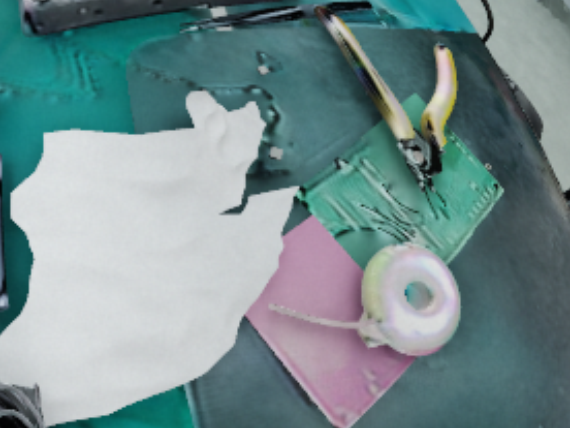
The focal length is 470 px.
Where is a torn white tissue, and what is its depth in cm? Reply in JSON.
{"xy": [151, 313], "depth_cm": 16.8}
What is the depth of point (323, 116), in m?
0.235
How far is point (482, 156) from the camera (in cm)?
24.7
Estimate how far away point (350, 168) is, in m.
0.221
